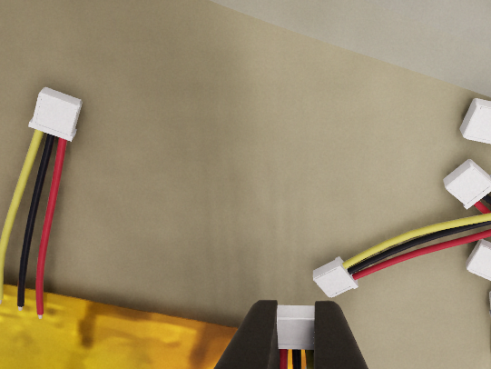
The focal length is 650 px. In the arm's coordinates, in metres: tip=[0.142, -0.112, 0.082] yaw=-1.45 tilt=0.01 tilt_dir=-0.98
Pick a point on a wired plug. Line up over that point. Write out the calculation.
Wired plug: at (53, 117)
Spot straight below the gripper: (300, 209)
Error right in the picture ≈ -0.039 m
Error up in the picture ≈ 0.022 m
Picture right, in the arm's axes = (cos(yaw), sin(yaw)) = (cos(-1.45), sin(-1.45)) = (0.121, -0.993)
Picture up, in the arm's axes = (-sin(yaw), cos(yaw)) = (0.993, 0.121)
Move = error right × picture right + error up × picture up = -0.039 × (0.121, -0.993) + 0.022 × (0.993, 0.121) = (0.017, 0.041) m
New position = tip + move = (0.142, -0.112) + (0.017, 0.041) = (0.159, -0.071) m
Length of the move = √(0.017² + 0.041²) = 0.044 m
Lined up before moving (within 0.02 m)? 0.044 ≥ 0.02, so no
